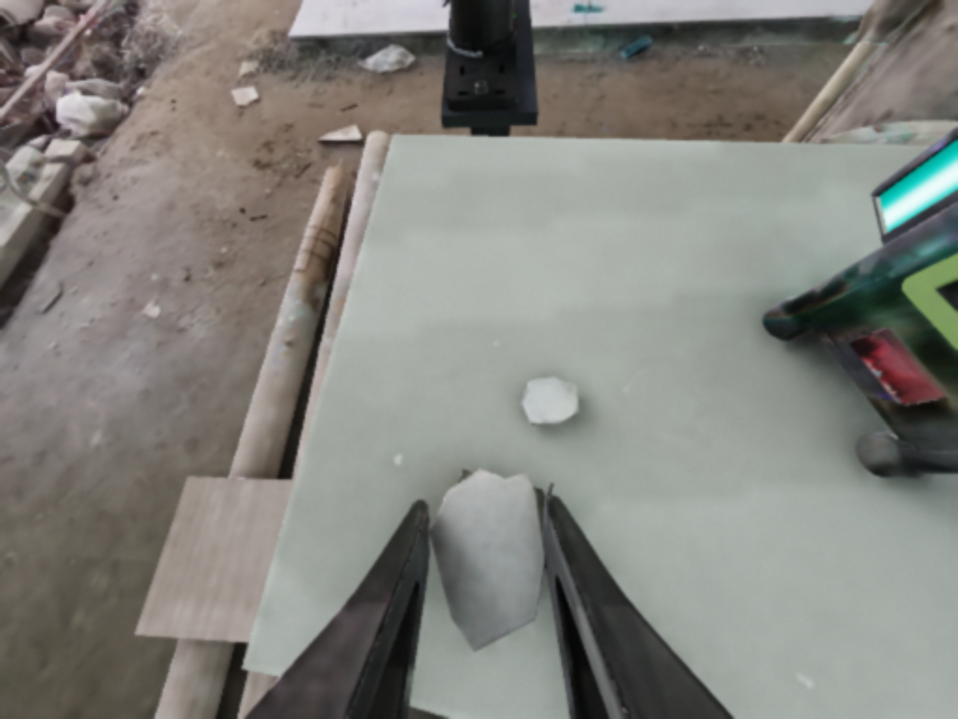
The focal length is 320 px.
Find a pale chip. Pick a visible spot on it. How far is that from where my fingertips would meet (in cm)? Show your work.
Where the fingertips would meet: pixel (486, 511), depth ≈ 9.7 cm
Pale chip: pixel (558, 401), depth ≈ 13.4 cm
Ahead = object depth − fingertip depth = 13.4 − 9.7 = 3.7 cm
Right of the fingertips ≈ 3.1 cm
Down from the fingertips ≈ -2.9 cm
Total distance = √(ahead² + right² + down²) = √(3.7² + 3.1² + (-2.9)²) = 5.6 cm
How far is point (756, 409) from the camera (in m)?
0.136
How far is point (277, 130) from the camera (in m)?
0.797
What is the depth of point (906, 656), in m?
0.106
